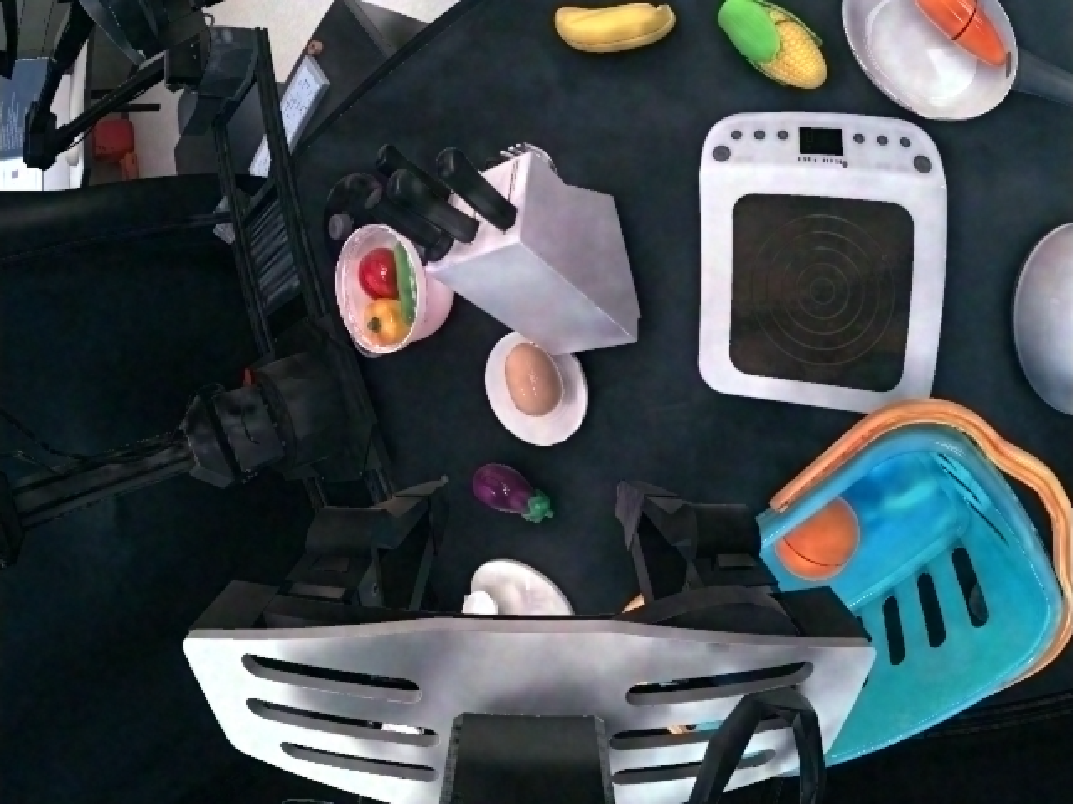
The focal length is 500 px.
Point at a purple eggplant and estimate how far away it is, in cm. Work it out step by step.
Position in the image: (520, 498)
Opposite edges: (474, 474), (553, 513)
Size in the image = sqrt((553 - 474)^2 + (513 - 474)^2) = 88 px
True size: about 7.9 cm
Distance from the camera = focal length * true size / size in the image = 500 * 7.9 / 88 = 44.9 cm
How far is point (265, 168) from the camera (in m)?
0.94
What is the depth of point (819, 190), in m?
0.24
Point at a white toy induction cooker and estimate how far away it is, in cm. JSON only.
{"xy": [854, 315], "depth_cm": 24.7}
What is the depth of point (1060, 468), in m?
0.20
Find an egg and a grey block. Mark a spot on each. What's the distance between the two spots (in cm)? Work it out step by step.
Egg: pixel (533, 371), depth: about 37.3 cm
Grey block: pixel (547, 298), depth: about 29.4 cm
Gap in the image plane: about 3.9 cm
Depth gap = 37.3 - 29.4 = 7.9 cm
Total distance = sqrt(gap in the image plane^2 + depth gap^2) = sqrt(3.9^2 + 7.9^2) = 8.8 cm
